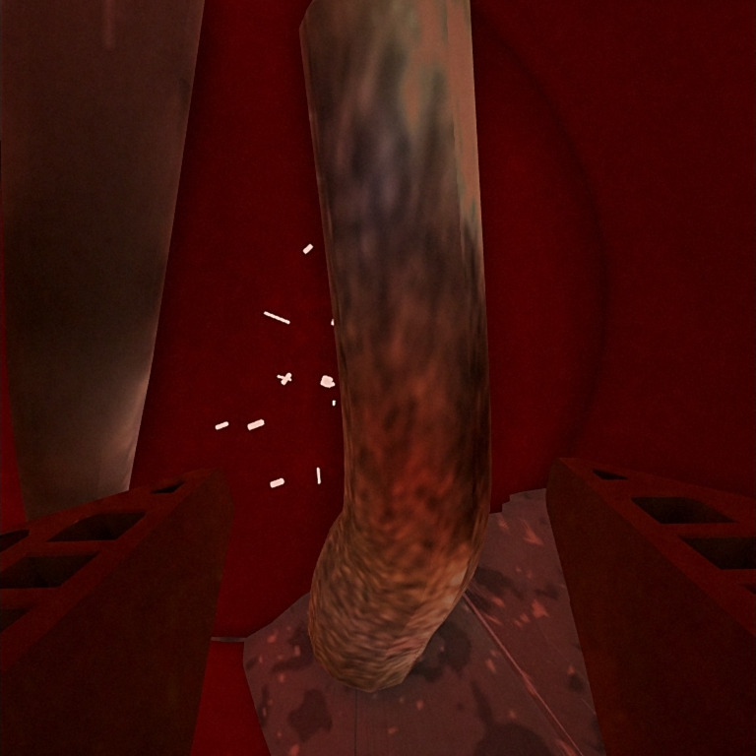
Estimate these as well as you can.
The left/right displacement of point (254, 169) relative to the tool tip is 3.3 cm left.
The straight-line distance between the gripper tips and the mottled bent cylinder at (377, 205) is 5.7 cm.
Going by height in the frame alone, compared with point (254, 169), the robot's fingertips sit lower.
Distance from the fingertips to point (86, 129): 8.6 cm.
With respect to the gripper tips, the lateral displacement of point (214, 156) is 4.2 cm left.
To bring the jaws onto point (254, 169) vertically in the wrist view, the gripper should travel 5.9 cm up.
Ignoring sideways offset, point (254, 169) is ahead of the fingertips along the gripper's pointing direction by 4.5 cm.
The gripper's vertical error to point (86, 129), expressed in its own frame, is 6.7 cm up.
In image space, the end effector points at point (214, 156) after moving up.
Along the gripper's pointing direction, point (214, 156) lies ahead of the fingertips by 4.4 cm.
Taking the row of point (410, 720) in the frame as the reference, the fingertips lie above it.
